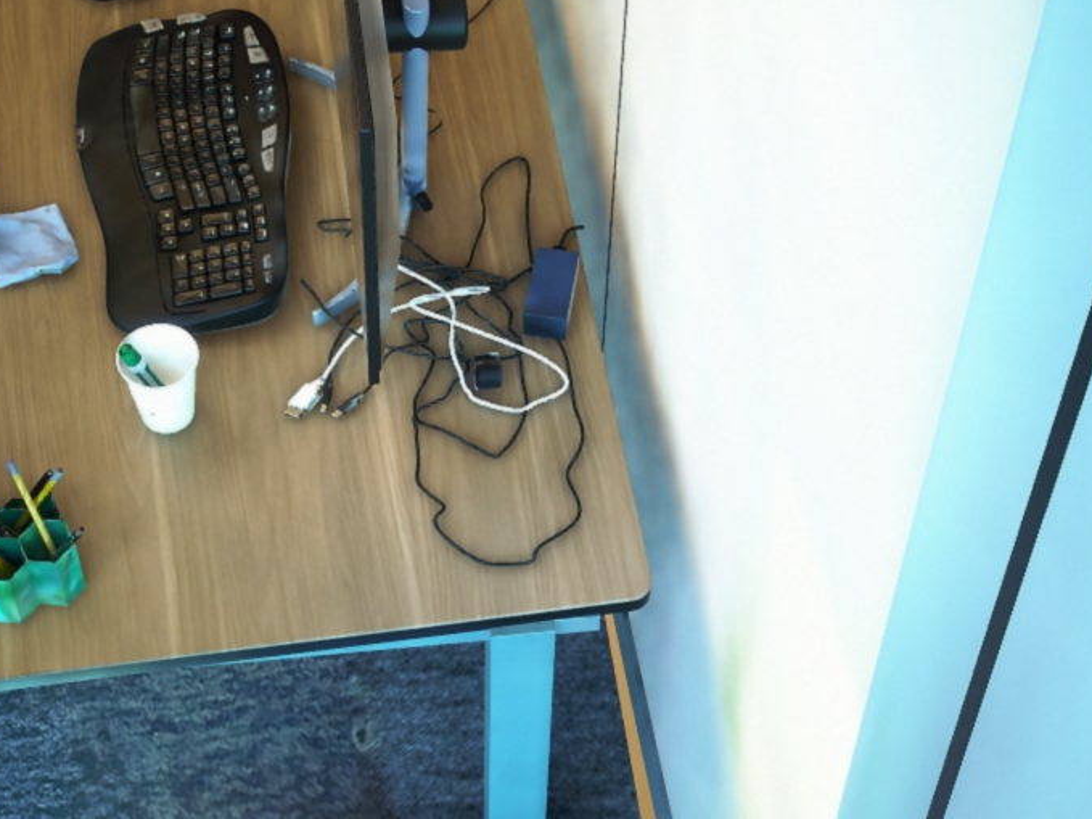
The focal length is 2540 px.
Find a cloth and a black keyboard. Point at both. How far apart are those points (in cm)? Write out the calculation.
Cloth: at (4, 243), depth ≈ 296.8 cm
Black keyboard: at (217, 242), depth ≈ 293.9 cm
Gap across the image ≈ 25.5 cm
Depth gap = 296.8 - 293.9 = 2.9 cm
Total distance = √(gap across the image² + depth gap²) = √(25.5² + 2.9²) = 25.7 cm
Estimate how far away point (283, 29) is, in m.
3.196
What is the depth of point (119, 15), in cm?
319.8
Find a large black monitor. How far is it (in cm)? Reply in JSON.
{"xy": [356, 81], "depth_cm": 246.7}
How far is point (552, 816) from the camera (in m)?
3.387
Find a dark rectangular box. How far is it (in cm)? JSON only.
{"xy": [554, 314], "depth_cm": 290.0}
